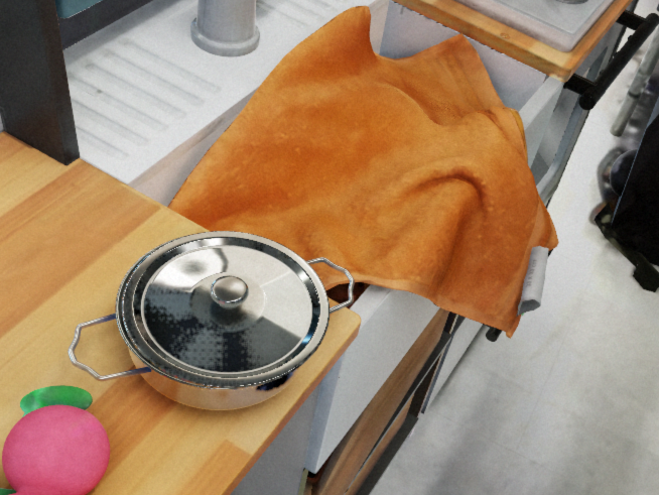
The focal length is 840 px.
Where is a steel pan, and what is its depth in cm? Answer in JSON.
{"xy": [209, 396], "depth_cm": 39.1}
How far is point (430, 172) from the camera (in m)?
0.570
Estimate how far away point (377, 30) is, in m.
0.725
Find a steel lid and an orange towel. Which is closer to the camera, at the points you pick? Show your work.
Steel lid: pixel (189, 302), depth: about 40.5 cm
Orange towel: pixel (464, 231), depth: about 57.3 cm
Comparison: 40.5 < 57.3
Closer to the camera: steel lid
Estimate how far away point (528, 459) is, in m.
1.118
